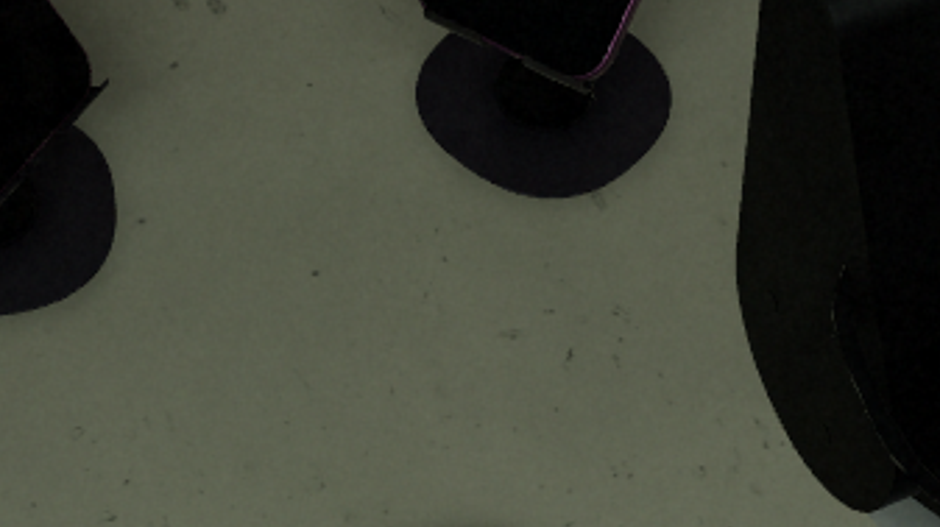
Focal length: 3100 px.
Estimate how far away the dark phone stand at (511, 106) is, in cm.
105.8
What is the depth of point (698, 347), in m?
1.02
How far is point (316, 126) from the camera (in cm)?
105.0
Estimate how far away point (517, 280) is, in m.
1.02
